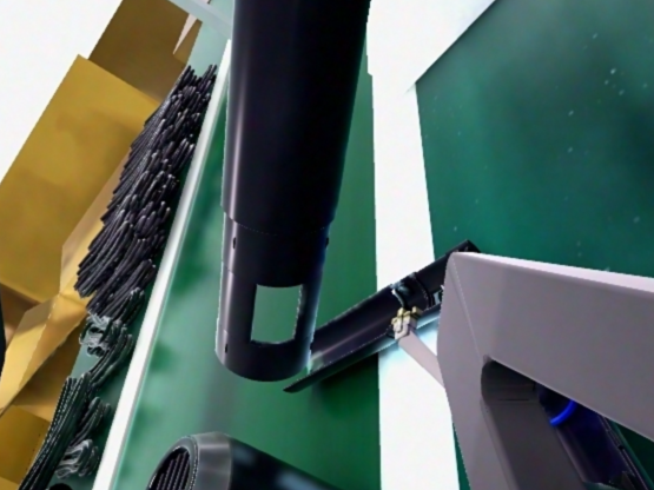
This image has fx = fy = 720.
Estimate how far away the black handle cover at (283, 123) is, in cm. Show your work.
True span ~ 3.4 cm
Edges: (226, 115), (349, 134)
Span in pixels = sqrt((349 - 226)**2 + (134 - 115)**2) = 124 px
Distance = focal length * true span / span in pixels = 720 * 3.4 / 124 = 19.7 cm
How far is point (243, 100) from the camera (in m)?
0.191
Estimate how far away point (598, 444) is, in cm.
23.4
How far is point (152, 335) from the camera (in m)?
0.883
